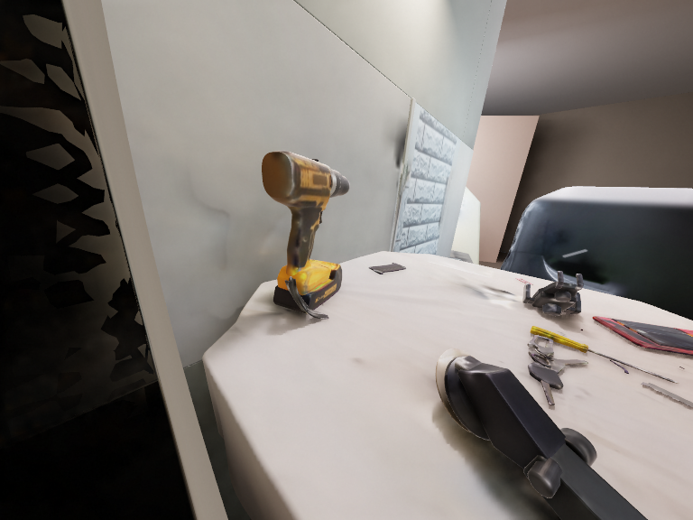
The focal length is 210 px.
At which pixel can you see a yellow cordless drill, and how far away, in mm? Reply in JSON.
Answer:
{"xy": [293, 190], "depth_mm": 254}

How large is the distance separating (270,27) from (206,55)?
0.404 ft

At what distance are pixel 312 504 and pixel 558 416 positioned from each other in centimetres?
22.1

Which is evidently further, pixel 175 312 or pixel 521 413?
pixel 175 312

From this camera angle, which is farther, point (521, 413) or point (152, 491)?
point (152, 491)

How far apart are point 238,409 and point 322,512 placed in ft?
0.314

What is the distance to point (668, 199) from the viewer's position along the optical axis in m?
0.857

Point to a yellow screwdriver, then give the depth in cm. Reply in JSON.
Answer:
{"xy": [535, 329], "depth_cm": 30.2}

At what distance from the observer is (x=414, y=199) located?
837mm

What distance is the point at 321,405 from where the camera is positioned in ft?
0.598

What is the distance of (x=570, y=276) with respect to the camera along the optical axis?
886 mm

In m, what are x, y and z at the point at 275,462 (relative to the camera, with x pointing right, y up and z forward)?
(-0.048, -0.138, 0.142)

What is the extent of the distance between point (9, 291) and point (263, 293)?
259mm

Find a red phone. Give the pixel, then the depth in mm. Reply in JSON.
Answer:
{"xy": [630, 331], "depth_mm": 317}

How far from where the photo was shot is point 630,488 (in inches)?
5.58

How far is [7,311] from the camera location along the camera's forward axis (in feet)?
0.725

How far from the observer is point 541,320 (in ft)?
1.141

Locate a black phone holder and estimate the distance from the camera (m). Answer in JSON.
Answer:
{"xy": [568, 301], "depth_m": 0.342}

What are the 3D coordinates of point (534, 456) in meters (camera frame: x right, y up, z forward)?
(0.116, -0.120, 0.128)

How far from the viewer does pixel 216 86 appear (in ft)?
0.983
